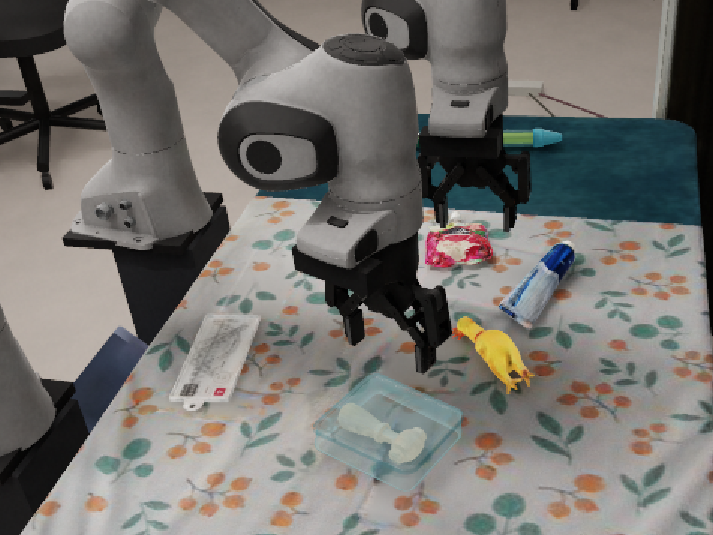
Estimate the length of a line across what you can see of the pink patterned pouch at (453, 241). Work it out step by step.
True size: about 9.2 cm
Opposite edges: (425, 245), (488, 238)
Size in the image = sqrt((488 - 425)^2 + (245 - 238)^2) = 63 px
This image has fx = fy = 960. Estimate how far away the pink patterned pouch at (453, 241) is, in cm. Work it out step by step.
Depth = focal length * true size / size in the image = 960 * 9.2 / 63 = 140.2 cm
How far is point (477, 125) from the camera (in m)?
1.06
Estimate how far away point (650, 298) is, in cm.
128.3
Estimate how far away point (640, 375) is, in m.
1.16
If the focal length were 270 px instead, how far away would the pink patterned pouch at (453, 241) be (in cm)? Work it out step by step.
Depth = focal length * true size / size in the image = 270 * 9.2 / 63 = 39.4 cm
